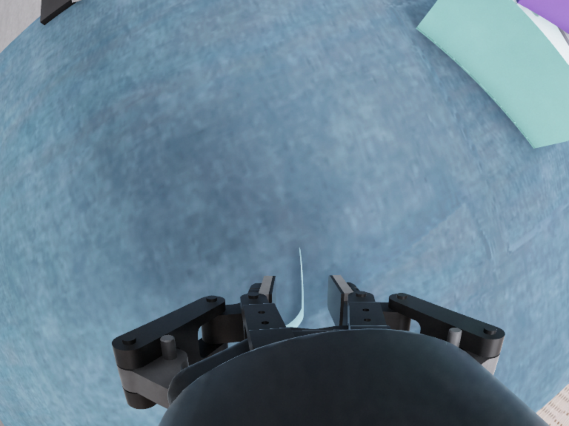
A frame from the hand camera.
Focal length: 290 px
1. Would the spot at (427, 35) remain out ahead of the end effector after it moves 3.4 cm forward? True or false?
true
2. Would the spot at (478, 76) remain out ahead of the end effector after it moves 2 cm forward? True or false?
true
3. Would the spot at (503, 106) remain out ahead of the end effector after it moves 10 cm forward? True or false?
false
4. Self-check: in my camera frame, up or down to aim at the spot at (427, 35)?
up
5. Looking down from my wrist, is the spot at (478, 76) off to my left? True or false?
false
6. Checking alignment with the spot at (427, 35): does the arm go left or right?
right
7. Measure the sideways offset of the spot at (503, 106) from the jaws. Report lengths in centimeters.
right 18.9 cm
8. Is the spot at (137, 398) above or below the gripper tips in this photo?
below
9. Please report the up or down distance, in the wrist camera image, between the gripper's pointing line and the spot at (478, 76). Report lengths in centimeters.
up 16.6 cm
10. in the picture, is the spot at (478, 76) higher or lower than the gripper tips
higher
